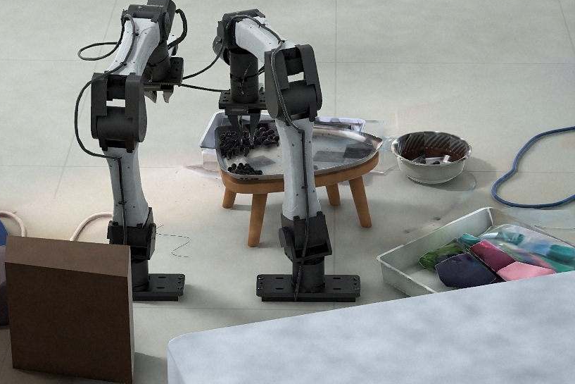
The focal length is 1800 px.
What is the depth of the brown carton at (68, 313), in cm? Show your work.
Physical size ~ 24.2 cm
Edges: (64, 375), (74, 241)
Apparent size = sqrt((74 - 64)**2 + (375 - 241)**2) = 134 px
Depth = focal length * physical size / apparent size = 1800 * 24.2 / 134 = 325.1 cm
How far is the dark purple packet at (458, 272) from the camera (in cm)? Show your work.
Physical size ~ 9.2 cm
Edges: (439, 278), (484, 266)
Apparent size = sqrt((484 - 439)**2 + (278 - 266)**2) = 47 px
Depth = focal length * physical size / apparent size = 1800 * 9.2 / 47 = 352.3 cm
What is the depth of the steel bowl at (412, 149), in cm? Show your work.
Physical size ~ 15.1 cm
Edges: (397, 157), (467, 157)
Apparent size = 467 - 397 = 70 px
Depth = focal length * physical size / apparent size = 1800 * 15.1 / 70 = 388.3 cm
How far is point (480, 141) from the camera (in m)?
4.072
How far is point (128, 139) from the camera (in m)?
3.271
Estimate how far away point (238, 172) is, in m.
3.568
